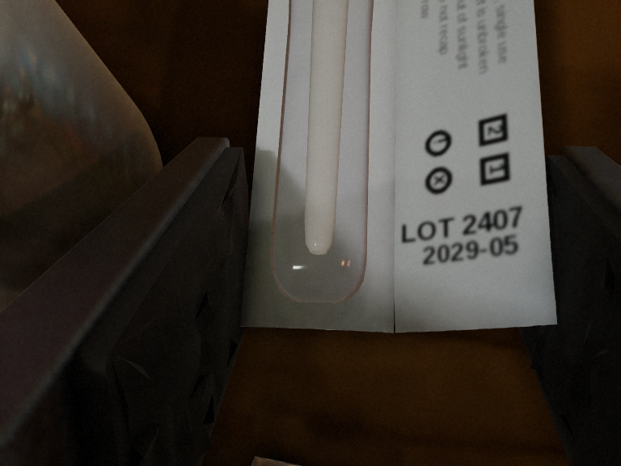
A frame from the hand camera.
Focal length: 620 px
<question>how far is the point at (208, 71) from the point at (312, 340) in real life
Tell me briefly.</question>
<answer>Around 5.2 centimeters, point to point.</answer>
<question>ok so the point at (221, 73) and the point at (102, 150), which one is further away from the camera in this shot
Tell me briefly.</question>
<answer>That would be the point at (221, 73).</answer>
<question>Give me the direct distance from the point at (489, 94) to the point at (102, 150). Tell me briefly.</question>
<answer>They're about 4.9 centimeters apart.</answer>
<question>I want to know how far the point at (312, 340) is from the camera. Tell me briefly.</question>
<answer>Around 10.1 centimeters.</answer>
